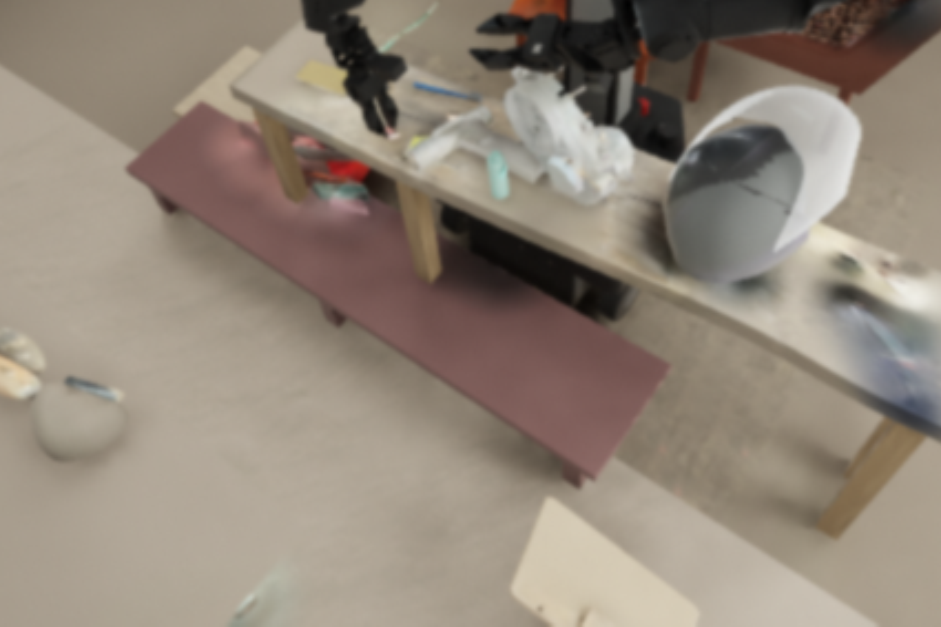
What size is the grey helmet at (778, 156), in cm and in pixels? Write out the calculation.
Actual size ~ 39.4 cm
Endpoints: (682, 269), (831, 95)
Apparent size = sqrt((831 - 682)**2 + (269 - 95)**2) = 229 px
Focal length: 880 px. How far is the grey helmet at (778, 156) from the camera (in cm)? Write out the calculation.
Depth = focal length * actual size / apparent size = 880 * 39.4 / 229 = 151.4 cm
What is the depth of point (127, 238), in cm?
280.5
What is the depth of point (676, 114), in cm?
236.7
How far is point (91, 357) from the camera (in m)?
2.56
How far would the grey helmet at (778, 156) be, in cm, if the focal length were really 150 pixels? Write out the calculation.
Depth = focal length * actual size / apparent size = 150 * 39.4 / 229 = 25.8 cm
